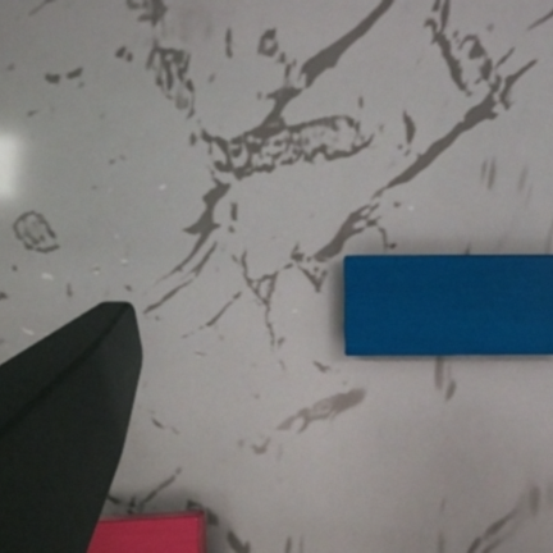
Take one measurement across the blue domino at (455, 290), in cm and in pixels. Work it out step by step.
Real span ≈ 2.0 cm
Endpoints: (455, 255), (455, 355)
Span in pixels = 355 − 255 = 100 px
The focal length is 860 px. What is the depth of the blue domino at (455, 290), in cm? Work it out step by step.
Distance from the camera = focal length × real span / span in pixels = 860 × 2.0 / 100 = 17.2 cm
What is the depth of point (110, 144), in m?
0.18
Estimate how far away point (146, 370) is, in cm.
17.3
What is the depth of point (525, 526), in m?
0.17
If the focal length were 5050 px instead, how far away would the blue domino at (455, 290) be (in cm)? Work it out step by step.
Distance from the camera = focal length × real span / span in pixels = 5050 × 2.0 / 100 = 101.0 cm
